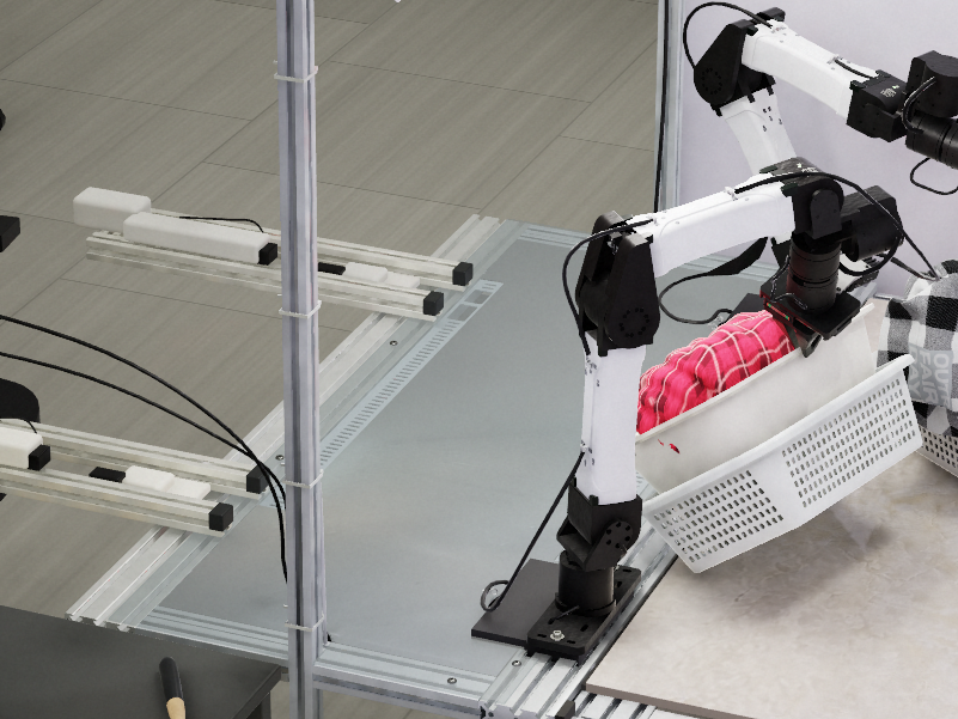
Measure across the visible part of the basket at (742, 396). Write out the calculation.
Physical size ≈ 30.6 cm
Edges: (652, 486), (872, 360)
Size in pixels = sqrt((872 - 652)^2 + (486 - 360)^2) = 254 px
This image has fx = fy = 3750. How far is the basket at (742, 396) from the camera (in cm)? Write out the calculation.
Distance from the camera = focal length * physical size / size in pixels = 3750 * 30.6 / 254 = 451.8 cm
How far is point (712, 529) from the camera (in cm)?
433.0
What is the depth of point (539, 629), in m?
4.22
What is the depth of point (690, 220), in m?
4.10
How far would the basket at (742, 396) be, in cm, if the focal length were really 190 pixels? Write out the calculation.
Distance from the camera = focal length * physical size / size in pixels = 190 * 30.6 / 254 = 22.9 cm
